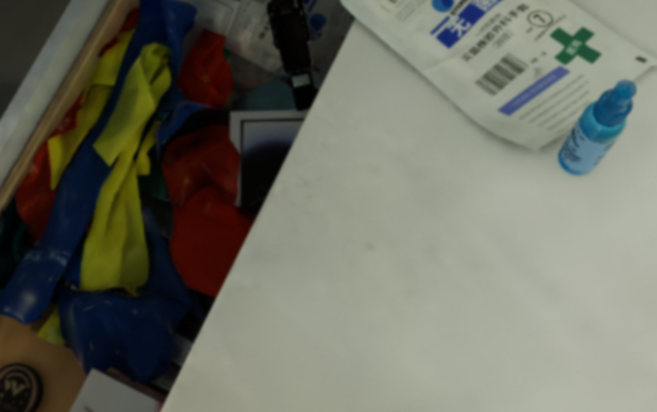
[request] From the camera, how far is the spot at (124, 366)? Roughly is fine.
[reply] About 70 centimetres
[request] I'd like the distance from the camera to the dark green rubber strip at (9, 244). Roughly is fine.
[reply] About 76 centimetres
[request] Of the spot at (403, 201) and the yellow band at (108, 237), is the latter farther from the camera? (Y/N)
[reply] Y
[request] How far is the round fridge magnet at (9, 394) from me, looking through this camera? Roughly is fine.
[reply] About 75 centimetres
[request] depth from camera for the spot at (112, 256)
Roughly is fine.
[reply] About 72 centimetres
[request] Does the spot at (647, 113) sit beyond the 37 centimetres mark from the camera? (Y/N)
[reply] Y
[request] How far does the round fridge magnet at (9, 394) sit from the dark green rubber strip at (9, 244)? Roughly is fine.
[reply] About 16 centimetres
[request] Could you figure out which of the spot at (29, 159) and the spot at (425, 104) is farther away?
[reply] The spot at (29, 159)
